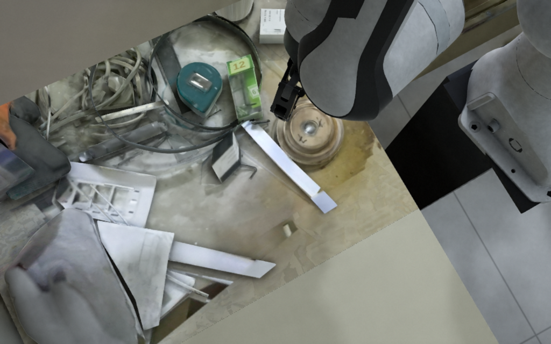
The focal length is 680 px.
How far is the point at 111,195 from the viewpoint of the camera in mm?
938

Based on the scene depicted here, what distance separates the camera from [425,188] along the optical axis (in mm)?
1267

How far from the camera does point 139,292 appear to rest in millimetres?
900

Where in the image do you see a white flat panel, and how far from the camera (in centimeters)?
[144, 268], 90.6 centimeters

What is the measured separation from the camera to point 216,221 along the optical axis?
3.103ft

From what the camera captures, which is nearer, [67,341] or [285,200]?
[67,341]

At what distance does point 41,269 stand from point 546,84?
66.5cm

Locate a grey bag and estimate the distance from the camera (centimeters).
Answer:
[92, 299], 87.4 centimeters

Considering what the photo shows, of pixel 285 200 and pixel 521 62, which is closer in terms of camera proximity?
pixel 521 62

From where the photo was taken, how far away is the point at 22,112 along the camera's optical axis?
36.90 inches

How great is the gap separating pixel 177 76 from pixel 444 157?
0.449 m

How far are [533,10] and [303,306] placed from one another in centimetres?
50.2

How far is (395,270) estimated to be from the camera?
0.941 meters

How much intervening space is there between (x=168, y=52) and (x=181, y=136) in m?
0.128

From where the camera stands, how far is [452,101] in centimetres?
93.3

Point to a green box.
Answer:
(247, 76)

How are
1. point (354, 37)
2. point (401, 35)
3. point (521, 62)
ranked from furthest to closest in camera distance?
point (521, 62) → point (401, 35) → point (354, 37)

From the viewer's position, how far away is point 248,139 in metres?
0.971

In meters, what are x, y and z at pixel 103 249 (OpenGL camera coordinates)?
(-0.230, -0.103, -0.911)

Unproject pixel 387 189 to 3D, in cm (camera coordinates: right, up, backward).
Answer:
(15.9, -2.5, -96.4)
